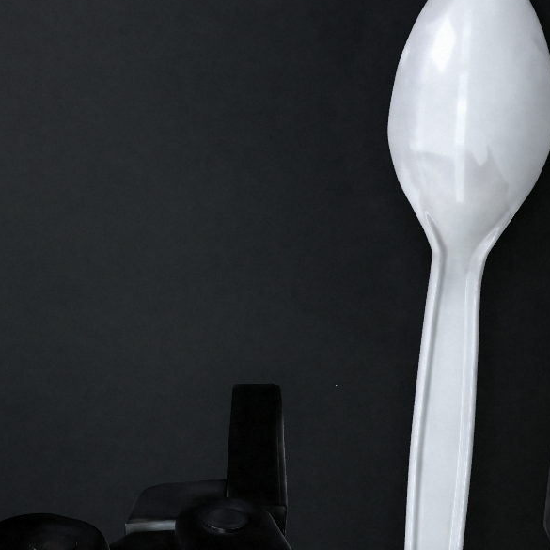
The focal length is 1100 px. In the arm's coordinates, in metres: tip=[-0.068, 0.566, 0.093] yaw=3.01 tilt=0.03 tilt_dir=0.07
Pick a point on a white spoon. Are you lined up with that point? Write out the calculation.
White spoon: pixel (478, 22)
Spot straight below the gripper: (376, 323)
Offset right in the picture ≈ 0.013 m
Offset up in the picture ≈ 0.062 m
Picture right, in the arm's axes = (cos(yaw), sin(yaw)) = (cos(3.01), sin(3.01)) = (-0.991, 0.131)
Picture up, in the arm's axes = (-sin(yaw), cos(yaw)) = (-0.131, -0.991)
Move = offset right · picture right + offset up · picture up = 0.013 · (-0.991, 0.131) + 0.062 · (-0.131, -0.991) = (-0.021, -0.060) m
New position = tip + move = (-0.068, 0.566) + (-0.021, -0.060) = (-0.089, 0.506) m
Distance to move = √((-0.021)² + (-0.060)²) = 0.064 m
Lined up (within 0.02 m)? 0.064 ≥ 0.02, so no
